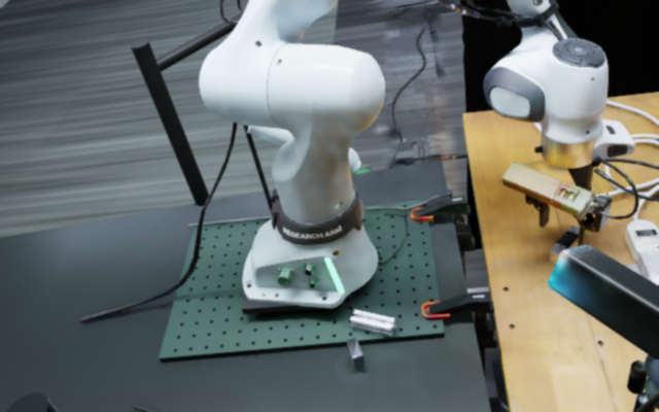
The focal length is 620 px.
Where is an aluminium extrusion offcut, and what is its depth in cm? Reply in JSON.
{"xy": [377, 323], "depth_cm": 92.2}
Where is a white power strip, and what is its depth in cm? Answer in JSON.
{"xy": [644, 243], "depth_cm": 104.8}
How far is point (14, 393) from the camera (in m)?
0.986
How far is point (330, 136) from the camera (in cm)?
77.3
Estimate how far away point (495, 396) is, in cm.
170.4
